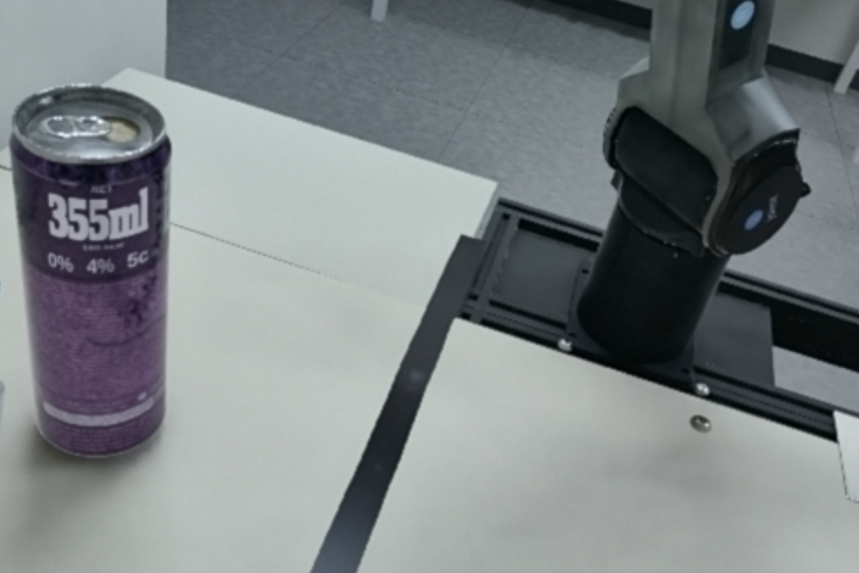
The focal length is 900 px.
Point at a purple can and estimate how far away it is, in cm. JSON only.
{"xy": [72, 202], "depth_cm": 31.5}
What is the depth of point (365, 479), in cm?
42.0
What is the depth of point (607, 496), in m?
0.44
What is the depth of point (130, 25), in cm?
69.2
